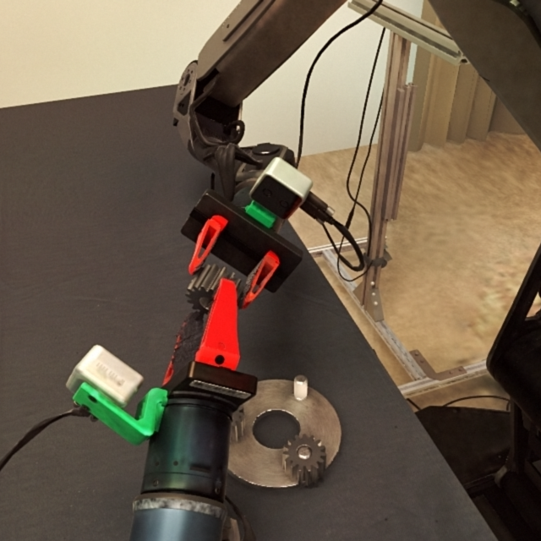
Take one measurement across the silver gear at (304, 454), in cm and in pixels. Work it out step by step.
Physical size ≈ 4.4 cm
Edge pixels: (304, 433), (304, 480)
Apparent size = 480 − 433 = 47 px
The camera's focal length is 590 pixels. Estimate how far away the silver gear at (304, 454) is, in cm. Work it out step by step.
Distance = focal length × physical size / apparent size = 590 × 4.4 / 47 = 55.2 cm
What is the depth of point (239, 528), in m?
0.550
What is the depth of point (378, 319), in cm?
188.3
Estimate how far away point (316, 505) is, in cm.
56.6
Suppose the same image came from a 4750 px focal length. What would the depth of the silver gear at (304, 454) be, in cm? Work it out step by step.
Distance = focal length × physical size / apparent size = 4750 × 4.4 / 47 = 444.7 cm
